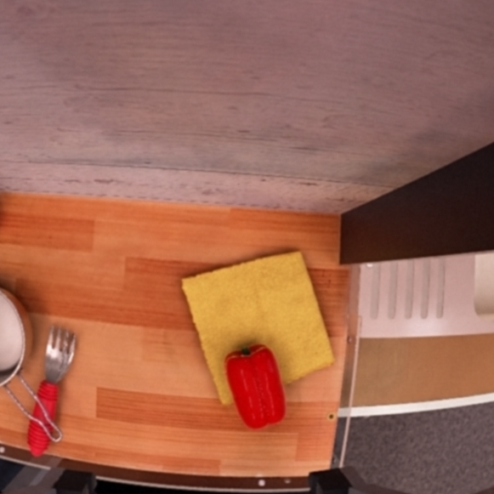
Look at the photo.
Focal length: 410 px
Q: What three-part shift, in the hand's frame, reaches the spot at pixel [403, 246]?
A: To get to the spot at pixel [403, 246]: 12.9 cm to the right, 9.0 cm up and 11.1 cm forward.
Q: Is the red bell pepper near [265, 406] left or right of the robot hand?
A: The red bell pepper near [265, 406]? right.
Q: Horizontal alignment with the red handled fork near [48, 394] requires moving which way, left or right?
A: Left for the red handled fork near [48, 394].
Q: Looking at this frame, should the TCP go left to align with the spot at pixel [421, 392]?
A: No
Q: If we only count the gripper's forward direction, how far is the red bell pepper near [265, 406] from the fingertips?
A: Estimated 19.2 cm.
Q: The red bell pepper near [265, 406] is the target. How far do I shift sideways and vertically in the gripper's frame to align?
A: In gripper coordinates, pointing the fingers straight at the red bell pepper near [265, 406] calls for a shift of 5.3 cm to the right and 3.4 cm down.
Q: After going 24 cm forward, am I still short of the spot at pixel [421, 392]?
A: Yes
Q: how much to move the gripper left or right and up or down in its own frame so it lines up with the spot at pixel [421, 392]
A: To center the spot at pixel [421, 392] on the tool axis, the gripper moves 27.0 cm to the right and 7.8 cm down.
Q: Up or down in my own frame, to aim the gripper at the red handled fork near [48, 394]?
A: For pointing at the red handled fork near [48, 394], the required vertical shift in the end effector's frame is down.
